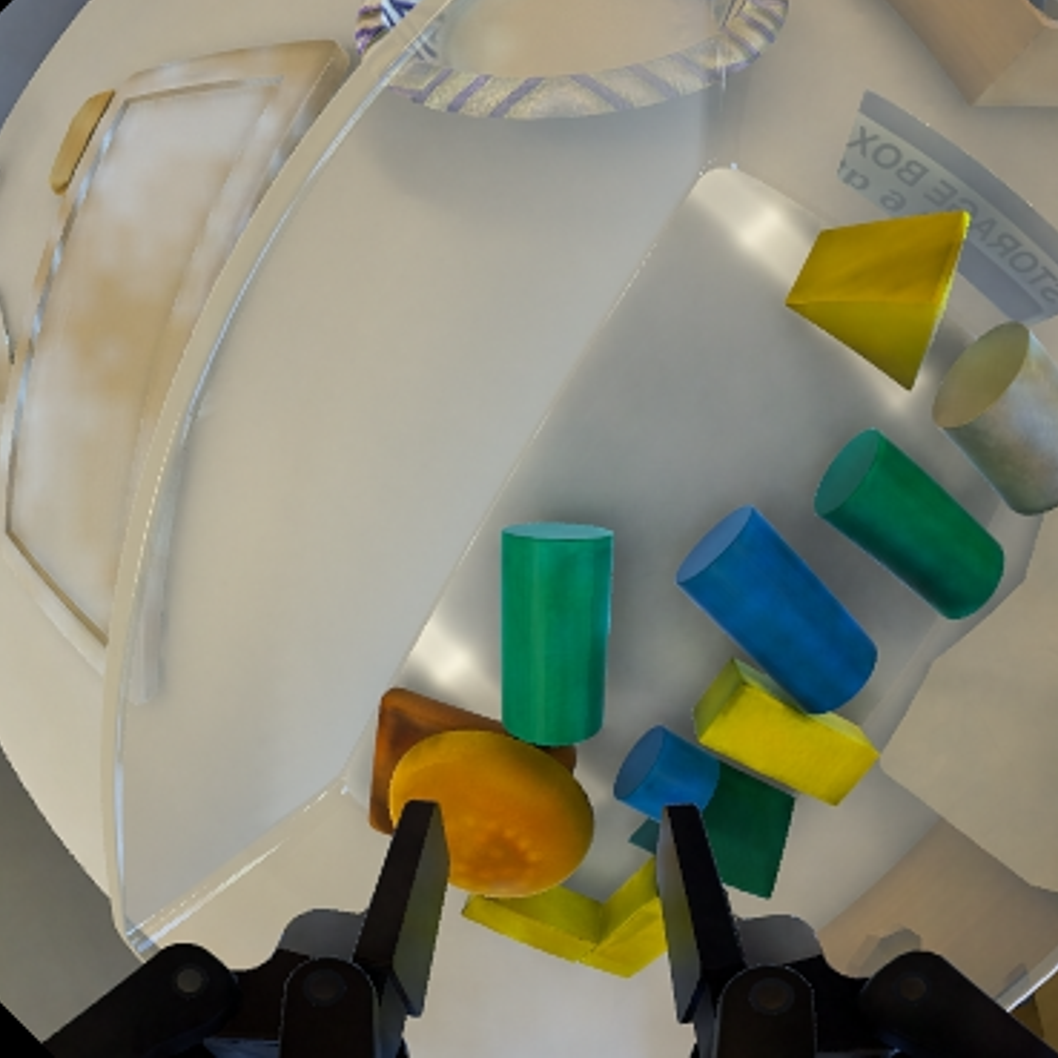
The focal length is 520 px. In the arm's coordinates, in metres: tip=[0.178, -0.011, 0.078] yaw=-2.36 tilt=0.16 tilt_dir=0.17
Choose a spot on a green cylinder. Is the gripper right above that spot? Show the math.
Green cylinder: at (549, 658)
Where the gripper would land: (577, 721)
Offset right in the image ≈ -0.006 m
Offset up in the image ≈ 0.020 m
Image right, in the arm's axes = (cos(yaw), sin(yaw)) = (cos(-2.36), sin(-2.36)) = (-0.710, -0.704)
Image up, in the arm's axes = (-sin(yaw), cos(yaw)) = (0.704, -0.710)
Move = offset right · image right + offset up · image up = -0.006 · (-0.710, -0.704) + 0.020 · (0.704, -0.710) = (0.018, -0.010) m
New position = tip + move = (0.178, -0.011) + (0.018, -0.010) = (0.196, -0.021) m
Length of the move = √(0.018² + (-0.010)²) = 0.021 m
Lined up (within 0.02 m)? 0.021 ≥ 0.02, so no
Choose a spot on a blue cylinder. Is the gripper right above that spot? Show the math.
Blue cylinder: at (729, 577)
Where the gripper would land: (577, 721)
Offset right in the image ≈ 0.038 m
Offset up in the image ≈ 0.043 m
Image right, in the arm's axes = (cos(yaw), sin(yaw)) = (cos(-2.36), sin(-2.36)) = (-0.710, -0.704)
Image up, in the arm's axes = (-sin(yaw), cos(yaw)) = (0.704, -0.710)
Move = offset right · image right + offset up · image up = 0.038 · (-0.710, -0.704) + 0.043 · (0.704, -0.710) = (0.003, -0.057) m
New position = tip + move = (0.178, -0.011) + (0.003, -0.057) = (0.181, -0.068) m
Length of the move = √(0.003² + (-0.057)²) = 0.057 m
Lined up (within 0.02 m)? 0.057 ≥ 0.02, so no
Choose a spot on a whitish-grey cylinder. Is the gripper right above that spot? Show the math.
Whitish-grey cylinder: at (1025, 408)
Where the gripper would land: (577, 721)
Offset right in the image ≈ 0.121 m
Offset up in the image ≈ 0.090 m
Image right, in the arm's axes = (cos(yaw), sin(yaw)) = (cos(-2.36), sin(-2.36)) = (-0.710, -0.704)
Image up, in the arm's axes = (-sin(yaw), cos(yaw)) = (0.704, -0.710)
Move = offset right · image right + offset up · image up = 0.121 · (-0.710, -0.704) + 0.090 · (0.704, -0.710) = (-0.023, -0.149) m
New position = tip + move = (0.178, -0.011) + (-0.023, -0.149) = (0.155, -0.160) m
Length of the move = √((-0.023)² + (-0.149)²) = 0.151 m
Lined up (within 0.02 m)? 0.151 ≥ 0.02, so no
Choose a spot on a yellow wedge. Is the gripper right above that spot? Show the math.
Yellow wedge: at (850, 268)
Where the gripper would land: (577, 721)
Offset right in the image ≈ 0.076 m
Offset up in the image ≈ 0.128 m
Image right, in the arm's axes = (cos(yaw), sin(yaw)) = (cos(-2.36), sin(-2.36)) = (-0.710, -0.704)
Image up, in the arm's axes = (-sin(yaw), cos(yaw)) = (0.704, -0.710)
Move = offset right · image right + offset up · image up = 0.076 · (-0.710, -0.704) + 0.128 · (0.704, -0.710) = (0.036, -0.144) m
New position = tip + move = (0.178, -0.011) + (0.036, -0.144) = (0.214, -0.155) m
Length of the move = √(0.036² + (-0.144)²) = 0.148 m
Lined up (within 0.02 m)? 0.148 ≥ 0.02, so no
